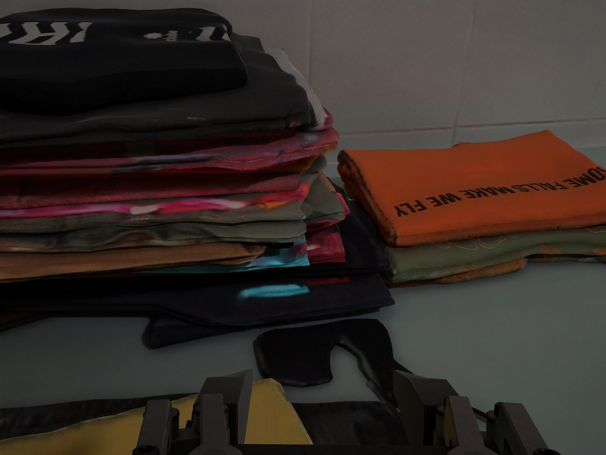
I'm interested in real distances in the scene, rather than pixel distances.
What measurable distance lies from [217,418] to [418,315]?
0.381 meters

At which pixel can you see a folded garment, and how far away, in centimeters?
[22,219], 41.4 centimeters

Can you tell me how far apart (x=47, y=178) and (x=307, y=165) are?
0.621 feet

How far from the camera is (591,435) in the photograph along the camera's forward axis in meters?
0.396

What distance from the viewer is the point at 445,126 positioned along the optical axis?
777 mm

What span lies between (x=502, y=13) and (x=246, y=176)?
44.4cm

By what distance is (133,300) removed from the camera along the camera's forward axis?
1.531ft

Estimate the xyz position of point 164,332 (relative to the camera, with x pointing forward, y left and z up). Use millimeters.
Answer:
(452, 104, -79)

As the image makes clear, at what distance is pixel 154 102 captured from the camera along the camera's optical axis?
40.0cm

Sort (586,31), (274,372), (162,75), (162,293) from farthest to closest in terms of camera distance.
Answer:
(586,31), (162,293), (274,372), (162,75)

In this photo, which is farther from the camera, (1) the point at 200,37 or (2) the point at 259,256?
(1) the point at 200,37

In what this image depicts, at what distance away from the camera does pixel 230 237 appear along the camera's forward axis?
432 mm

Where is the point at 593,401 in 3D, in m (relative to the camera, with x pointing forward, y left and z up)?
(0.422, -0.204, -0.122)

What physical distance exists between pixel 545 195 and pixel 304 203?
24.8 centimetres

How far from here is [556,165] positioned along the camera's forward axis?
62.6cm

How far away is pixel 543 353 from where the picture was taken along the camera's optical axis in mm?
464

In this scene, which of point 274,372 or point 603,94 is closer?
point 274,372

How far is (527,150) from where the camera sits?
656 millimetres

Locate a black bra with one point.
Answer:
[278,351]
